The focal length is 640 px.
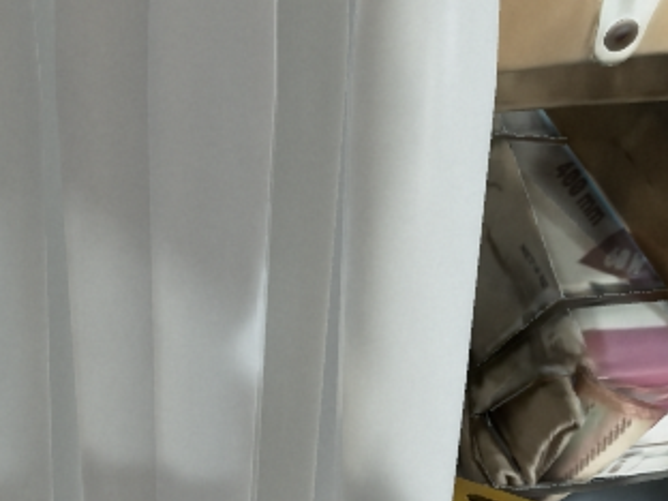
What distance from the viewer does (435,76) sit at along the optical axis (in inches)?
1.64

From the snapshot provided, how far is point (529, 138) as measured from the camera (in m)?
0.663

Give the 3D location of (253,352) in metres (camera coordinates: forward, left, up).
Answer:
(0.052, 0.007, -0.008)

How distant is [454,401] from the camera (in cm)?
5.3

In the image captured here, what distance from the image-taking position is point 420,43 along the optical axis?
0.135 feet

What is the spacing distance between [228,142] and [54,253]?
2.2cm

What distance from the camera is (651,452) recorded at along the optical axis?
2.127 ft

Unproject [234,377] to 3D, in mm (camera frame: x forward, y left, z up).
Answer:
(51, 8, -10)

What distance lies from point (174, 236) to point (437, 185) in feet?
0.060

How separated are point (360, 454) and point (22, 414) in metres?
0.029

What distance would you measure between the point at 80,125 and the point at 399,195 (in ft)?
0.073

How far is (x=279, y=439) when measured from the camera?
71 millimetres

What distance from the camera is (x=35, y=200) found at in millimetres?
45

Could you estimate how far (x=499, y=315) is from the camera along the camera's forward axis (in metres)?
0.598

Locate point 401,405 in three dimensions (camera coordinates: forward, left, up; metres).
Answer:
(0.051, -0.005, -0.012)

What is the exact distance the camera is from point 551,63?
181 mm
